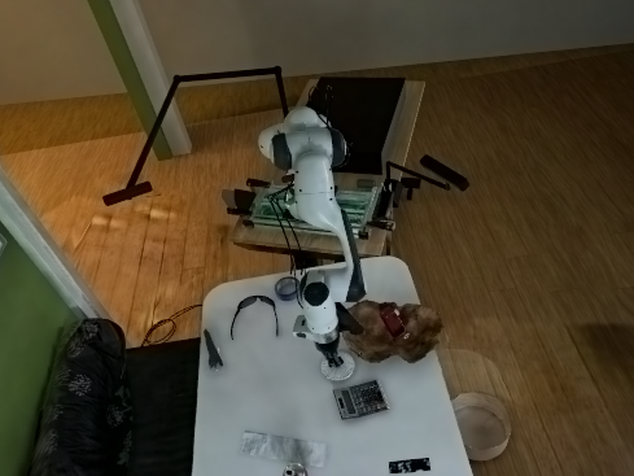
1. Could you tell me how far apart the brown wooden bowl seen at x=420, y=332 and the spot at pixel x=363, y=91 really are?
Just about 1.33 m.
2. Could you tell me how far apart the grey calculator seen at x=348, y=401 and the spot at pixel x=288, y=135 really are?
Just about 0.78 m.
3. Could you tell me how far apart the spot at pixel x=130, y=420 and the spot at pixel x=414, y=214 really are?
Just about 1.98 m.
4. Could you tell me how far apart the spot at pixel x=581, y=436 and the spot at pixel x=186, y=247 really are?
Just about 2.28 m.
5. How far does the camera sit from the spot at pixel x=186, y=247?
The spot at pixel x=186, y=247 sits about 3.16 m away.
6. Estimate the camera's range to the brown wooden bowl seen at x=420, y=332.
I'd estimate 1.64 m.
